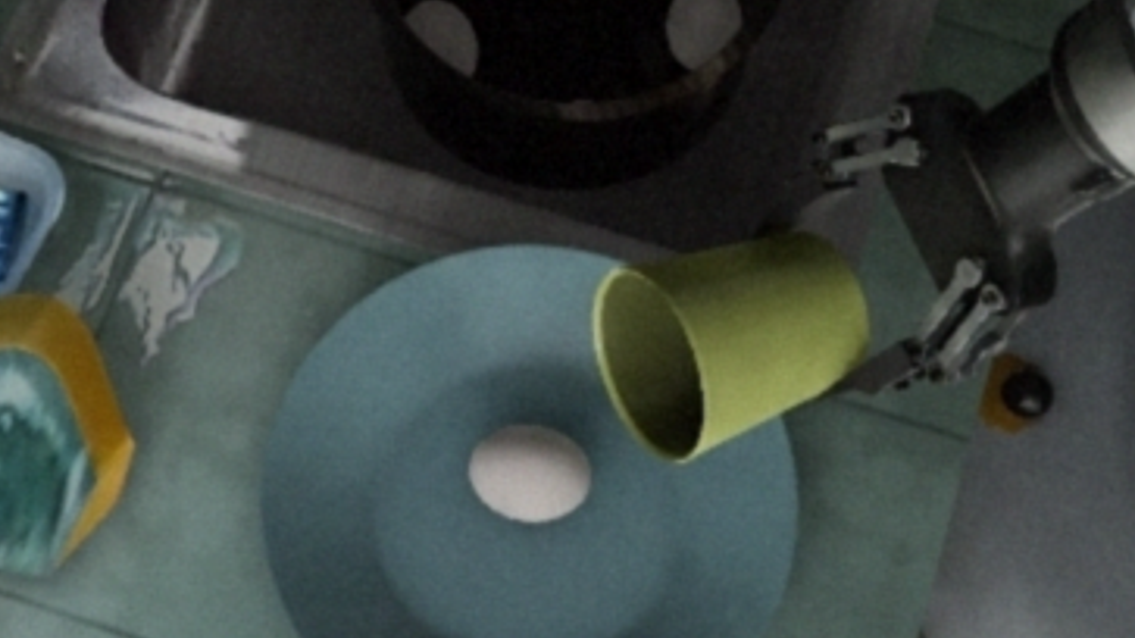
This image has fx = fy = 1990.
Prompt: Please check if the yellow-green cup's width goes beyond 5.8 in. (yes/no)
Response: no

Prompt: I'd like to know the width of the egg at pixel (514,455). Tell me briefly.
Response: 2.1 in or so.

